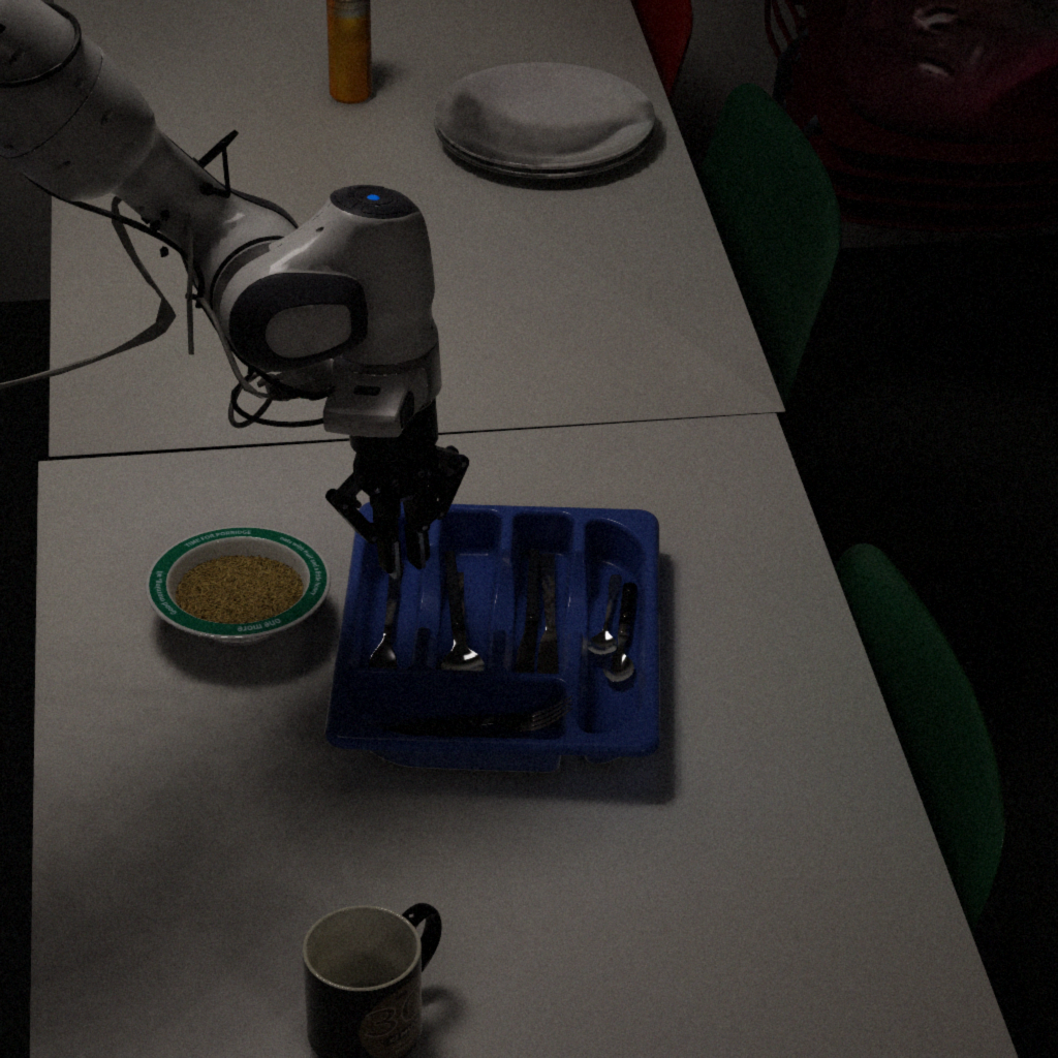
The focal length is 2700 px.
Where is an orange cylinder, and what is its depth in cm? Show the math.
Location: (340, 20)
Endpoints: (327, 52), (371, 51)
Apparent span = sqrt((371 - 327)^2 + (52 - 51)^2) = 44 px
Actual span: about 5.3 cm
Distance = focal length * actual span / apparent span = 2700 * 5.3 / 44 = 325.2 cm
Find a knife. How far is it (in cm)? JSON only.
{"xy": [549, 645], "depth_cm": 244.1}
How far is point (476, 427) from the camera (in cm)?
273.4
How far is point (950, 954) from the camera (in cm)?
214.5
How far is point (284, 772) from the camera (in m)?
2.307
